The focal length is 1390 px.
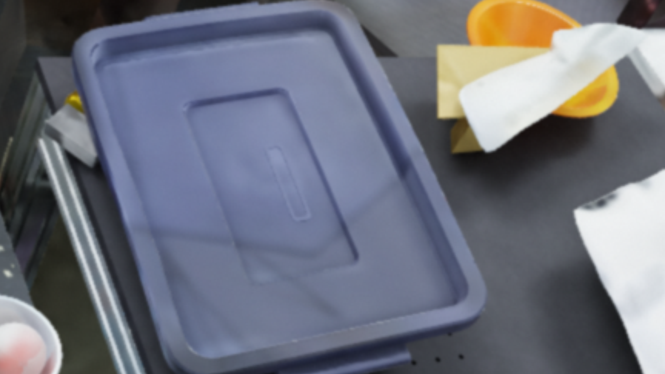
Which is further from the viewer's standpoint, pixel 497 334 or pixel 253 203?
pixel 497 334

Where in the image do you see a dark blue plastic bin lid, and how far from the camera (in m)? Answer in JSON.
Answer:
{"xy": [285, 197], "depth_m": 1.174}

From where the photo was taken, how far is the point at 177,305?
108.5cm

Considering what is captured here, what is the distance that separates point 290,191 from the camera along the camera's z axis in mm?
1180

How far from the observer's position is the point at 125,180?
1.121 meters

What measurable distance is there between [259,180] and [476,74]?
316mm

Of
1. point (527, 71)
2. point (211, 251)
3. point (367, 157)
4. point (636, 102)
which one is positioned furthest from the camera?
point (636, 102)

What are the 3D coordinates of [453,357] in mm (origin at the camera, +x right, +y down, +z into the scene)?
(105, 148, 1212)

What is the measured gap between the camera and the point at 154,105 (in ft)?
3.931

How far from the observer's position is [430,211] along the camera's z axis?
46.06 inches

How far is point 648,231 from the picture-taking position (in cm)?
131.3

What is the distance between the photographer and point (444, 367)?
3.939ft

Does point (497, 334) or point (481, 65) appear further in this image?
point (481, 65)

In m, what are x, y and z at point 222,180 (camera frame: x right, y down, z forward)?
(-0.093, -0.005, 1.172)

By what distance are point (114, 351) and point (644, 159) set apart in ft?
2.140

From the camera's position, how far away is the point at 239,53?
1252 mm

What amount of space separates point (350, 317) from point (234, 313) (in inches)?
3.66

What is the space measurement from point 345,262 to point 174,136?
0.182m
